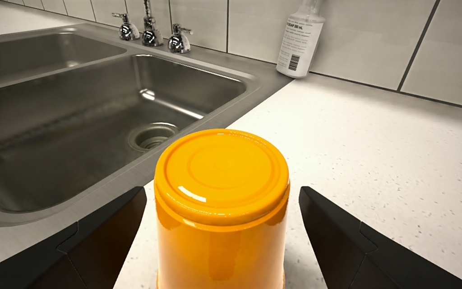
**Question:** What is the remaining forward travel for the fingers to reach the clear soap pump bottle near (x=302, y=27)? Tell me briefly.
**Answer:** It's 0.407 metres.

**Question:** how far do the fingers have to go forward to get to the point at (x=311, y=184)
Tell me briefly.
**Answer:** About 0.108 metres, forward only.

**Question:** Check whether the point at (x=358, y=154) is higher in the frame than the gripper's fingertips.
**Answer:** Yes.

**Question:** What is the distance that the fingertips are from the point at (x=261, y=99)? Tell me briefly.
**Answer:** approx 0.326 metres

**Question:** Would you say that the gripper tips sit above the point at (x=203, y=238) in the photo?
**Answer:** Yes.

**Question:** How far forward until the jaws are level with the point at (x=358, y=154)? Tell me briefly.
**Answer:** Roughly 0.163 metres ahead of the tips.

